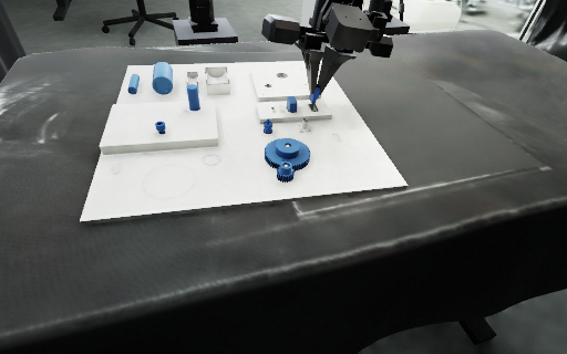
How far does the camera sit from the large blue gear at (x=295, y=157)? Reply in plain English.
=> The depth at the large blue gear at (x=295, y=157) is 42.9 centimeters.
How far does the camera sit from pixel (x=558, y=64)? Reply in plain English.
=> The depth at pixel (x=558, y=64) is 77.1 centimeters.
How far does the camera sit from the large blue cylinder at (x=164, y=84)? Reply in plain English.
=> The depth at the large blue cylinder at (x=164, y=84) is 53.6 centimeters.
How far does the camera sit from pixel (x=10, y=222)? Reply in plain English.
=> The depth at pixel (x=10, y=222) is 34.5 centimeters.
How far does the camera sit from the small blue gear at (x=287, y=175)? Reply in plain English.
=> The depth at the small blue gear at (x=287, y=175) is 40.3 centimeters.
